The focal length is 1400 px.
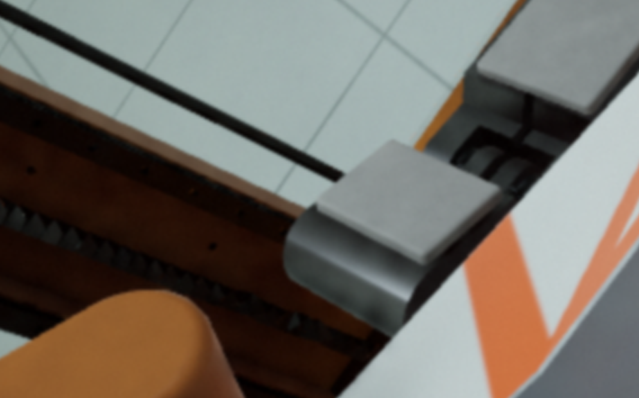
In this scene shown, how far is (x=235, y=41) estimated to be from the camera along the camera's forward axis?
1920 millimetres

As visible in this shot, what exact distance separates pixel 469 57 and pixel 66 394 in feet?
4.941

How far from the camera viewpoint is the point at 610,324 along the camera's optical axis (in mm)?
144

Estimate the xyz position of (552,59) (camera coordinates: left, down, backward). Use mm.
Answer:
(-42, -25, -251)

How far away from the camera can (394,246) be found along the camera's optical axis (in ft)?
0.748

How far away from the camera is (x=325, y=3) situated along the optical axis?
181.2 centimetres

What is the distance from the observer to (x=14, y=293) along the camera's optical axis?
0.855 metres

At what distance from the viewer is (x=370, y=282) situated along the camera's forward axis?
22.7 centimetres

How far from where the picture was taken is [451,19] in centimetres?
164.1

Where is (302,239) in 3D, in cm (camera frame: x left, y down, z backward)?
(0.3, 0.7, -23.8)

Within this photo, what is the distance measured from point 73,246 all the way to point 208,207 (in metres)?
0.087

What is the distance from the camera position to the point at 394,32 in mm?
1701

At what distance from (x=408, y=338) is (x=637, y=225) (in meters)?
0.037

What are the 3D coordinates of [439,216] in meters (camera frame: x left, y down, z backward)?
(-0.020, 0.003, -0.229)

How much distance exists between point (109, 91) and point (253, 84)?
33.0 cm

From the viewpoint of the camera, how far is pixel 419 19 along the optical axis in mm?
1678
